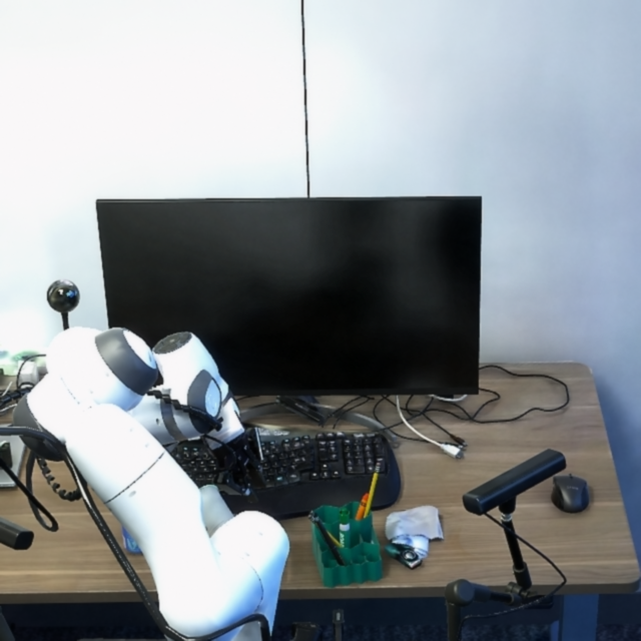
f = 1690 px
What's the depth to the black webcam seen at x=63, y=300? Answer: ~10.5 ft.
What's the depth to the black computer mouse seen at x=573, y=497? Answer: ~10.1 ft.
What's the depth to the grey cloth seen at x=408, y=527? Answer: ~10.0 ft.
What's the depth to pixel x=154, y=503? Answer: ~7.3 ft.
